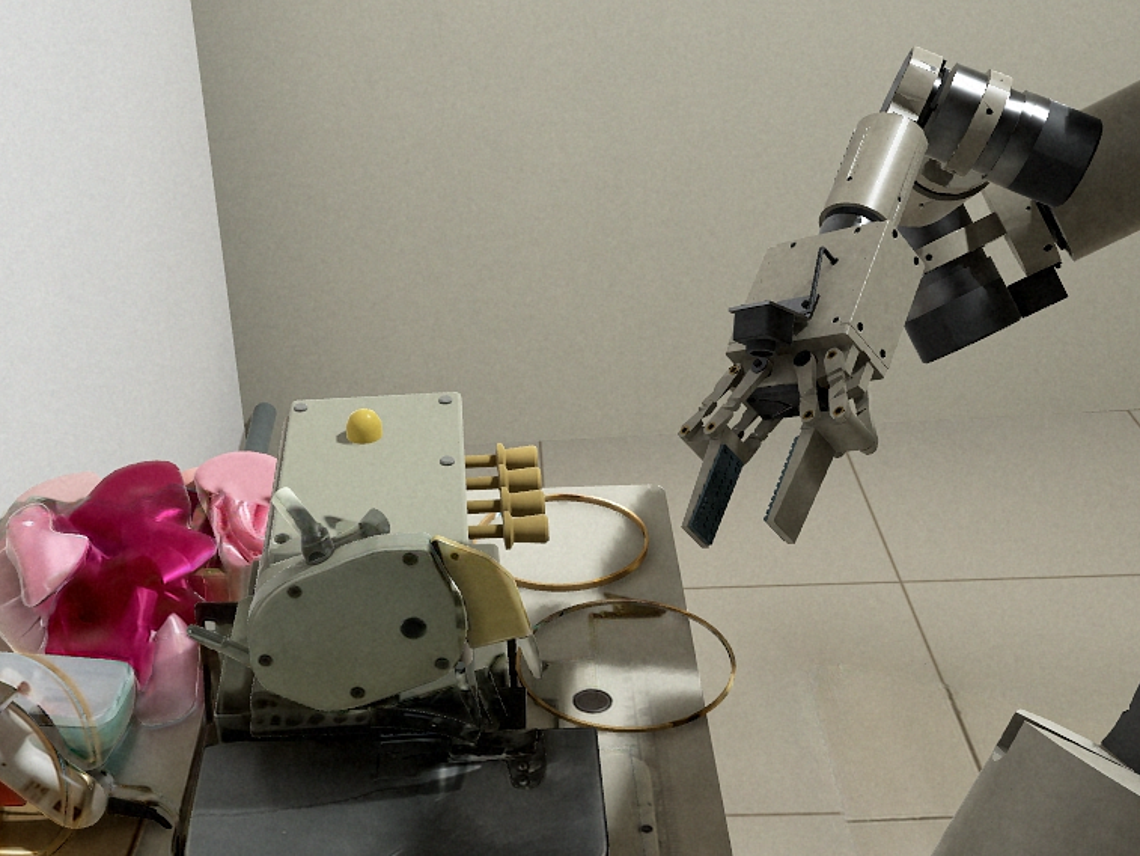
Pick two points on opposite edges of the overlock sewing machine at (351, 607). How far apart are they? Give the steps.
Physical size ≈ 14.3 cm
Endpoints: (195, 640), (456, 585)
Size in the image = √((456 - 195)² + (640 - 585)²) = 267 px
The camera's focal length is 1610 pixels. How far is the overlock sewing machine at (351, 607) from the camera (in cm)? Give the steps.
Depth = focal length × physical size / size in the image = 1610 × 14.3 / 267 = 86.2 cm
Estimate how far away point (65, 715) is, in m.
1.015
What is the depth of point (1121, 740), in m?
0.460
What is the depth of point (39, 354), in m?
1.729
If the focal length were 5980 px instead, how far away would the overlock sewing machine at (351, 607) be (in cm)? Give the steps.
Depth = focal length × physical size / size in the image = 5980 × 14.3 / 267 = 320.3 cm
